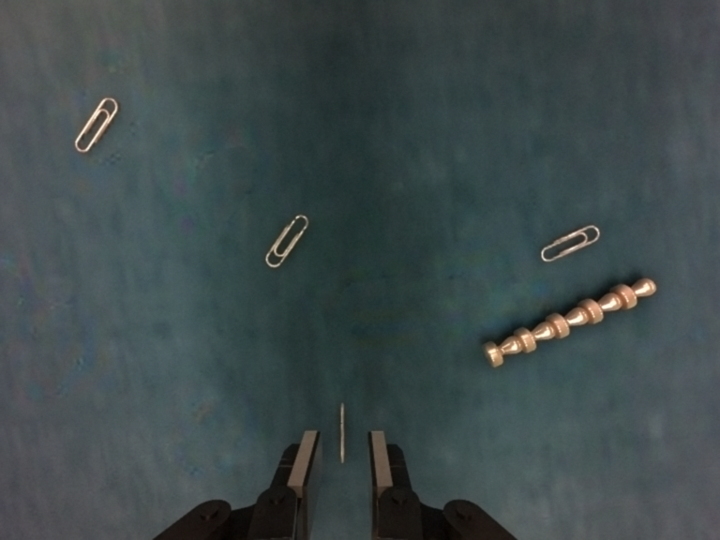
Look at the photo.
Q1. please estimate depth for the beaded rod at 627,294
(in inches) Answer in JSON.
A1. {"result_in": 6.3}

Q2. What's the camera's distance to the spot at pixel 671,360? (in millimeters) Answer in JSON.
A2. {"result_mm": 173}

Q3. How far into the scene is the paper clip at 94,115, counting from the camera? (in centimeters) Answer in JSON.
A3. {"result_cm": 16.4}

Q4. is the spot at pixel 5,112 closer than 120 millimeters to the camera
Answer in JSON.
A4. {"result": false}

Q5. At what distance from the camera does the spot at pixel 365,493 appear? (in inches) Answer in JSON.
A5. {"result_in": 7.1}

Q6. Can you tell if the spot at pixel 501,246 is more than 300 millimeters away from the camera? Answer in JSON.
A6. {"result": false}

